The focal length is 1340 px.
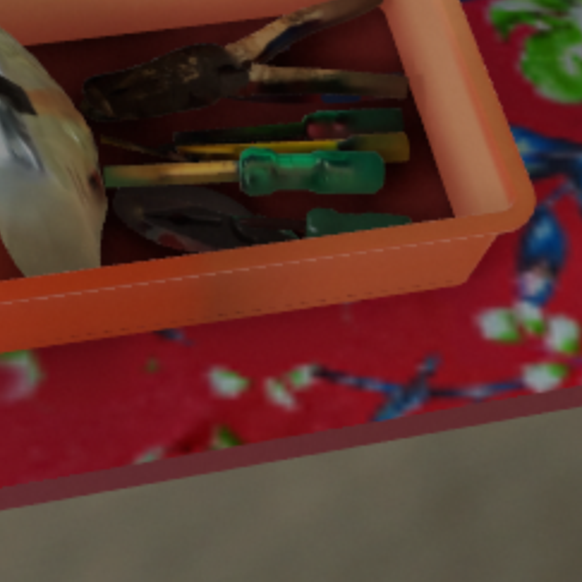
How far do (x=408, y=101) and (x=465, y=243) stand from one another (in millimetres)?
120

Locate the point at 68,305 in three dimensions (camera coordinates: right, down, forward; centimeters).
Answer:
(-9.2, 0.6, 55.5)

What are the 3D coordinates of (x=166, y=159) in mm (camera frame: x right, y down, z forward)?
(-60, -63, 640)

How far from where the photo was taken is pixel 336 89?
64.7 cm

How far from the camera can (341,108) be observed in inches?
26.11

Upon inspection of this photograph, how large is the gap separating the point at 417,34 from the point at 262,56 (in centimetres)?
7.8

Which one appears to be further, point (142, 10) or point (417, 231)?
point (142, 10)

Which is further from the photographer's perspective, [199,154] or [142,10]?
[142,10]

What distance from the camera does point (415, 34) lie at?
2.163 ft

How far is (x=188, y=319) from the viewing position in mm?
592

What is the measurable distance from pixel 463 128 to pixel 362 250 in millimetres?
101

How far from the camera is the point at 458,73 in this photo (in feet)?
1.998

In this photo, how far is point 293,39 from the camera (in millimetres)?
665

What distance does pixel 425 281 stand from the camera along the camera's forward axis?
1.986ft

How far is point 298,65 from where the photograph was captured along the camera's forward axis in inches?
26.67

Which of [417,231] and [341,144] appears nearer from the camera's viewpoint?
[417,231]

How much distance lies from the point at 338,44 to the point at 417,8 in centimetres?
5.3
